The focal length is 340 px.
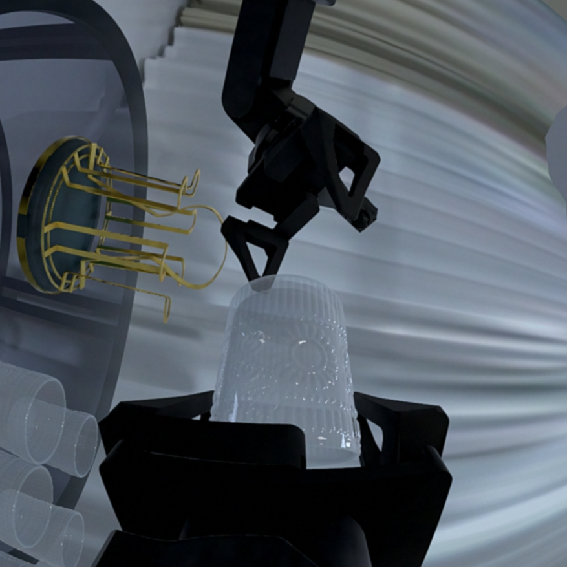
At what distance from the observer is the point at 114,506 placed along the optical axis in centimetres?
8.1

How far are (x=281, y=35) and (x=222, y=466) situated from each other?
348 millimetres

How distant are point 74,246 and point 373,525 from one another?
454mm

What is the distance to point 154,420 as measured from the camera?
0.102m

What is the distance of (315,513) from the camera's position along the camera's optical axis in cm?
7.2

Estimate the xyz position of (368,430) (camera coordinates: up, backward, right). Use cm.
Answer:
(-7.6, -15.9, 4.3)

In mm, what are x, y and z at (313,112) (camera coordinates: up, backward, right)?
(121, -217, 21)

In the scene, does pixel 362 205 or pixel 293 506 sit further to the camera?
pixel 362 205

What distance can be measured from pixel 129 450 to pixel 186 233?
1.207 ft

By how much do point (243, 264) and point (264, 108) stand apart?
6.60 inches

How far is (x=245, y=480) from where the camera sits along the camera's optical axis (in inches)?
3.02

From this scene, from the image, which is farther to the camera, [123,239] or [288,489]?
[123,239]

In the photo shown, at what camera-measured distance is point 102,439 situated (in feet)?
0.321

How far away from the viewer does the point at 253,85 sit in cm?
29.7

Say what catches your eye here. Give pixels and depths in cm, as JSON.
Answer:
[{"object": "gold cup rack", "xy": [42, 159], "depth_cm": 27.0}, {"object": "clear glass", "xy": [309, 375], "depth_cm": 14.8}]

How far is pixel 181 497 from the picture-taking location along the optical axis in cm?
7.9

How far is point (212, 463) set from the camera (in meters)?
0.083

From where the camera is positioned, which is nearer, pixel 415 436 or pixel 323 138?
pixel 415 436
